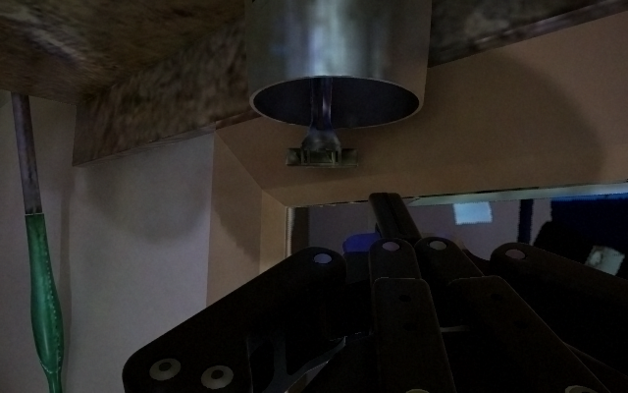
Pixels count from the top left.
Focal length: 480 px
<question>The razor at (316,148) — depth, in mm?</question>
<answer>Roughly 258 mm from the viewpoint.</answer>
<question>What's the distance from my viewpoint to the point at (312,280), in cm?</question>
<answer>Somewhere near 11.2 cm.</answer>
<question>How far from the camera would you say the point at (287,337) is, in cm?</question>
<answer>That's 12.3 cm.</answer>
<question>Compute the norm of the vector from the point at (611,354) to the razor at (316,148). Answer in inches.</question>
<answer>Roughly 6.7 in.</answer>
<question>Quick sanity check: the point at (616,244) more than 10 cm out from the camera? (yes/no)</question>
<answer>Yes</answer>
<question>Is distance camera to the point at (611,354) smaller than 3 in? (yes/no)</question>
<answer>No</answer>
